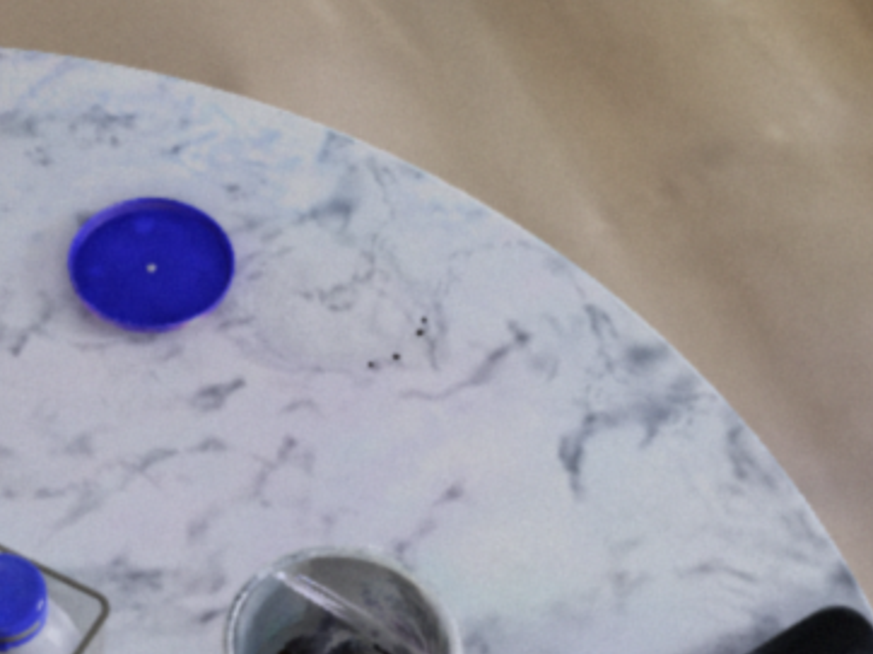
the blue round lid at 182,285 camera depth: 122.1 cm
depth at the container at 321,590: 97.5 cm
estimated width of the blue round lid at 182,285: 8.9 cm
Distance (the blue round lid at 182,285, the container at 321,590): 30.0 cm
